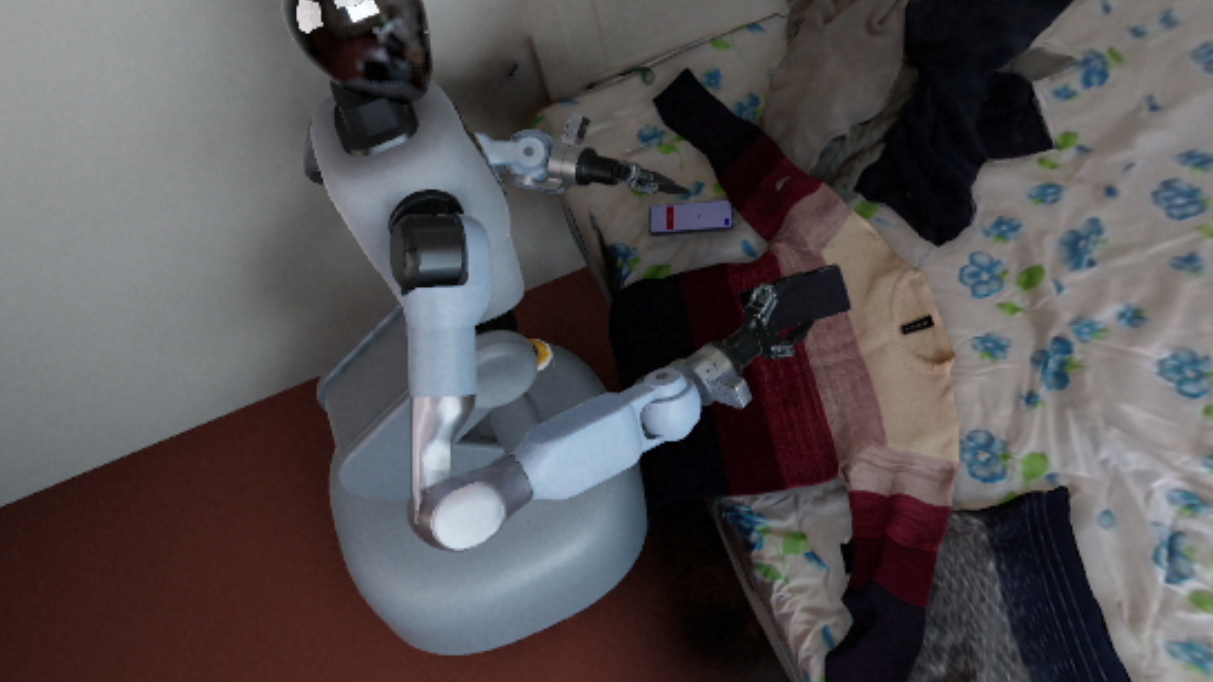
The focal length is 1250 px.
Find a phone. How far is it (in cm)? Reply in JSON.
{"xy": [663, 219], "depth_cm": 234.8}
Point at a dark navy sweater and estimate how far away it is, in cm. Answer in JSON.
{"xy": [968, 83], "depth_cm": 236.7}
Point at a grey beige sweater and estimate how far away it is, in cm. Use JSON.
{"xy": [857, 148], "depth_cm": 236.0}
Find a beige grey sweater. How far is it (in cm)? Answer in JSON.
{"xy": [870, 5], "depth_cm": 257.7}
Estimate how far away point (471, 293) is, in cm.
164.1
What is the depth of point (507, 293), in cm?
194.6
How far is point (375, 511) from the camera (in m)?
2.266
